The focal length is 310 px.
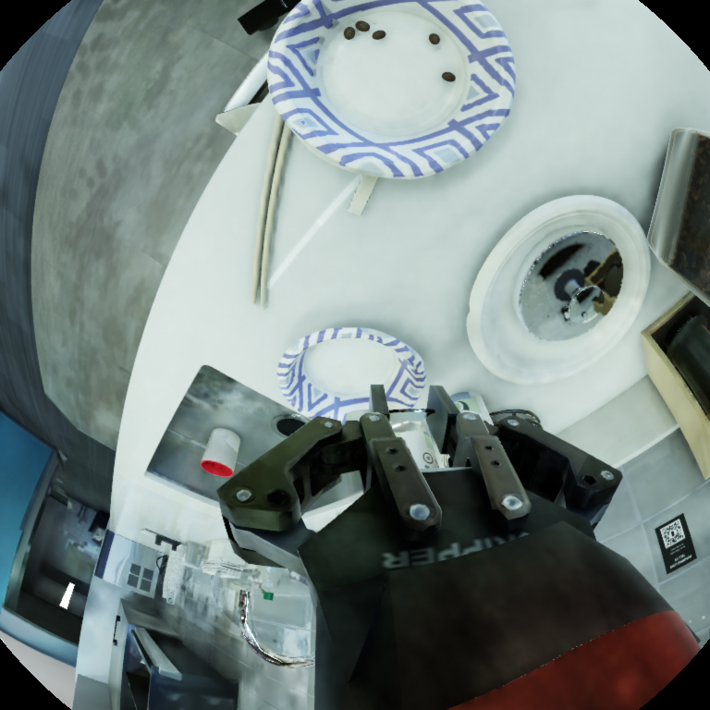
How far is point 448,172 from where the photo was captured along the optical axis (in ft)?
0.664

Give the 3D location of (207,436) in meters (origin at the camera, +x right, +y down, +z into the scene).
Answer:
(-0.411, 0.228, 0.786)

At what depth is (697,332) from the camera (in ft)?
0.740

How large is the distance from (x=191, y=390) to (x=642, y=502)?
0.885 meters

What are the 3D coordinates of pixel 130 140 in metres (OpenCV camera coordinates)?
(-0.850, -0.815, 0.770)

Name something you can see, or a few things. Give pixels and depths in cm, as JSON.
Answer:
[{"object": "white plate", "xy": [497, 345], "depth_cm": 30.6}, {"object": "mug", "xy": [217, 449], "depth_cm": 69.5}, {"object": "silver lid", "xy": [570, 289], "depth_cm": 24.1}, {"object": "bowl", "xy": [422, 133], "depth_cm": 17.5}]

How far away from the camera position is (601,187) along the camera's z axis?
0.618ft

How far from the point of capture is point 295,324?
306mm

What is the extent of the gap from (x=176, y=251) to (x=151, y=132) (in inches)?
41.71

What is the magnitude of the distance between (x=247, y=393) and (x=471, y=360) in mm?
485

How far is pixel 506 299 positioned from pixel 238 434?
714 millimetres

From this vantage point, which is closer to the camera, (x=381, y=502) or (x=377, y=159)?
(x=381, y=502)

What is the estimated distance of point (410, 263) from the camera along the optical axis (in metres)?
0.259

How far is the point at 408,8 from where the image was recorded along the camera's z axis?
0.111 meters

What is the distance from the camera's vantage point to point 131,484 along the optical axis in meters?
0.715

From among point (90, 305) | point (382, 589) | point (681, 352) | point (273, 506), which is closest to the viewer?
point (382, 589)

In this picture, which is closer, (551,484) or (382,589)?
(382,589)

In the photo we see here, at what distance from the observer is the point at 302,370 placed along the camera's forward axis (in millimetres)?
336
